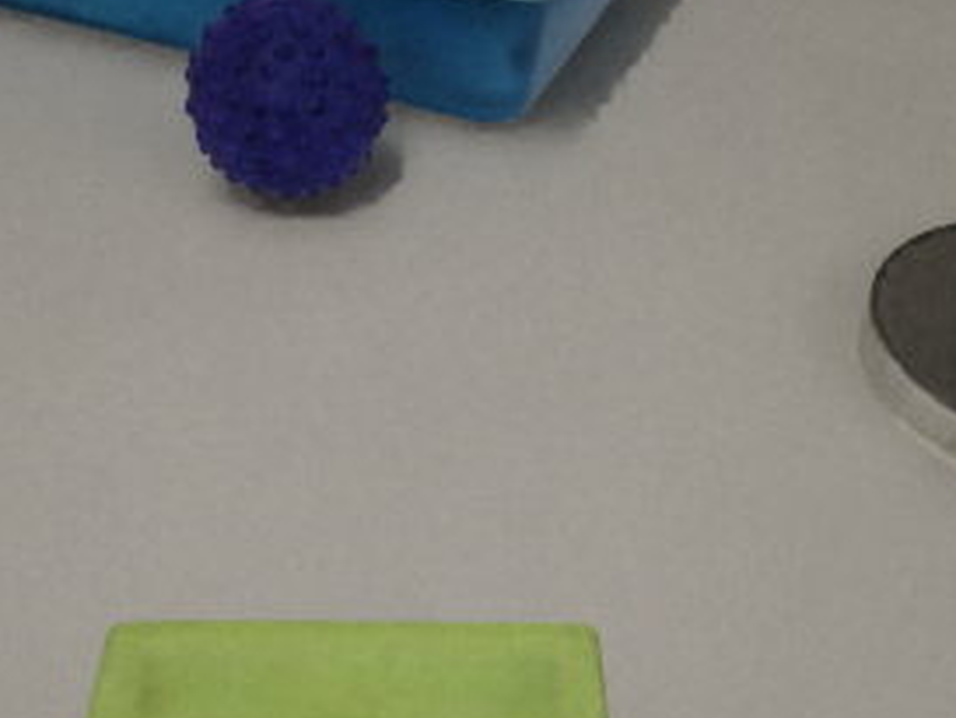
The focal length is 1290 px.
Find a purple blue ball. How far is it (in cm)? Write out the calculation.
Position in the image: (295, 103)
Edge pixels: (189, 94), (388, 94)
Apparent size = 388 - 189 = 199 px
Physical size: about 8.2 cm
Depth = focal length * physical size / apparent size = 1290 * 8.2 / 199 = 53.2 cm
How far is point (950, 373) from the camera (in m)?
0.47
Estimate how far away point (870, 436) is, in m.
0.47
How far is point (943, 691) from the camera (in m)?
0.39
